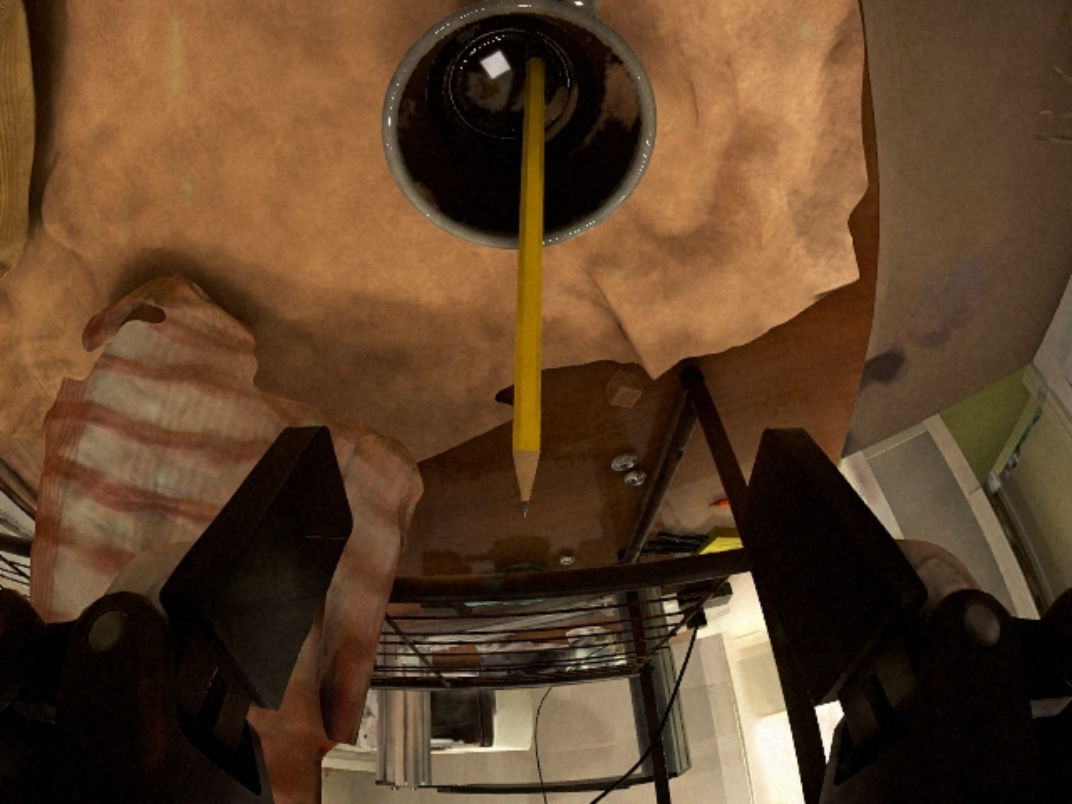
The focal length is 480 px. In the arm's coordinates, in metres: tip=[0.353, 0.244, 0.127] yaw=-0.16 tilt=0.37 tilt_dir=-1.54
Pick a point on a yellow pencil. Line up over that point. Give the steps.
Yellow pencil: pixel (531, 180)
Spot straight below the gripper: (520, 229)
Gap right in the image ~ 0.004 m
Gap up in the image ~ 0.011 m
Image right, in the arm's axes = (cos(yaw), sin(yaw)) = (cos(-0.16), sin(-0.16)) = (0.987, -0.159)
Image up, in the arm's axes = (-sin(yaw), cos(yaw)) = (0.159, 0.987)
Move = gap right * image right + gap up * image up = 0.004 * (0.987, -0.159) + 0.011 * (0.159, 0.987) = (0.006, 0.010) m
New position = tip + move = (0.353, 0.244) + (0.006, 0.010) = (0.359, 0.254) m
Distance to move = sqrt(0.006**2 + 0.010**2) = 0.012 m
Lined up before the move (within 0.02 m)? 0.012 < 0.02, so yes
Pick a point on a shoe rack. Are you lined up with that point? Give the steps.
Shoe rack: pixel (734, 486)
Spot straight below the gripper: (520, 229)
Gap right in the image ~ 0.115 m
Gap up in the image ~ -0.153 m
Image right, in the arm's axes = (cos(yaw), sin(yaw)) = (cos(-0.16), sin(-0.16)) = (0.987, -0.159)
Image up, in the arm's axes = (-sin(yaw), cos(yaw)) = (0.159, 0.987)
Move = gap right * image right + gap up * image up = 0.115 * (0.987, -0.159) + (-0.153) * (0.159, 0.987) = (0.089, -0.169) m
New position = tip + move = (0.353, 0.244) + (0.089, -0.169) = (0.442, 0.075) m
Distance to move = sqrt(0.089**2 + (-0.169)**2) = 0.191 m
Lined up (within 0.02 m)? 0.191 >= 0.02, so no
